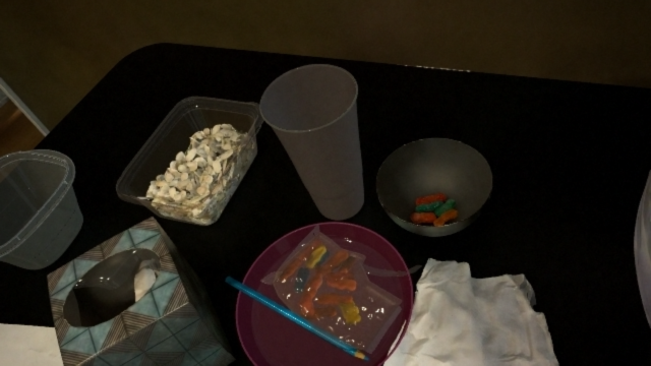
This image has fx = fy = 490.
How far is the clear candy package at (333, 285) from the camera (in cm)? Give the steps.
Physical span ≈ 13.8 cm
Opposite edges: (283, 262), (397, 315)
Span in the image = √((397 − 283)² + (315 − 262)²) = 126 px
Depth = focal length × physical span / span in the image = 490 × 13.8 / 126 = 53.7 cm
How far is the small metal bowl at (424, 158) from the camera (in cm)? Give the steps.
Physical span ≈ 12.4 cm
Opposite edges: (376, 187), (492, 187)
Span in the image = 492 − 376 = 116 px
Depth = focal length × physical span / span in the image = 490 × 12.4 / 116 = 52.4 cm
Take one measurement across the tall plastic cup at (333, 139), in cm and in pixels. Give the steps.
Physical span ≈ 15.8 cm
Opposite edges: (291, 70), (364, 189)
Span in the image = √((364 − 291)² + (189 − 70)²) = 140 px
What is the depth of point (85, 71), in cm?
118.2
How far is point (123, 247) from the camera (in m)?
0.461
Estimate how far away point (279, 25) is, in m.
0.805
